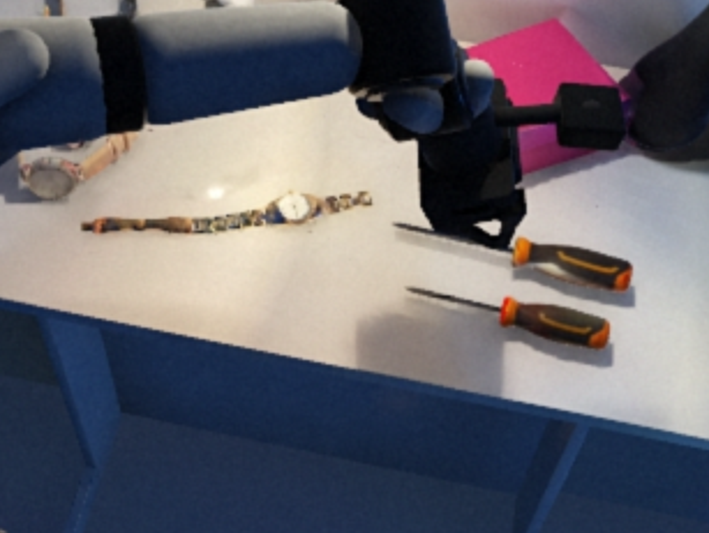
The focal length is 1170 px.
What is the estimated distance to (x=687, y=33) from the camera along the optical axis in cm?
98.3

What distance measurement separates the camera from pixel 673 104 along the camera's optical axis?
1.021m

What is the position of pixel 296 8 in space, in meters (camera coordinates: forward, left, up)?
(0.633, 0.032, 0.142)

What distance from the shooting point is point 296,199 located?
102.4 centimetres

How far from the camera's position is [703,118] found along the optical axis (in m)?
1.040

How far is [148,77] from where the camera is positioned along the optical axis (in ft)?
1.968

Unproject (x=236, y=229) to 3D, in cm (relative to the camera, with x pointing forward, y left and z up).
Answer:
(101.3, 10.2, 3.3)

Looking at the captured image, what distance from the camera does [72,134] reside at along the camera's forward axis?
1.979 feet

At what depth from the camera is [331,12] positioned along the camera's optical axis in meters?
0.635

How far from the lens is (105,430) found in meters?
1.988

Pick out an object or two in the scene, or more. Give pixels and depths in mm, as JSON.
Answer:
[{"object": "metal link watch band", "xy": [312, 206], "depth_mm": 1022}, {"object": "beige strap watch", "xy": [42, 181], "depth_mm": 999}]
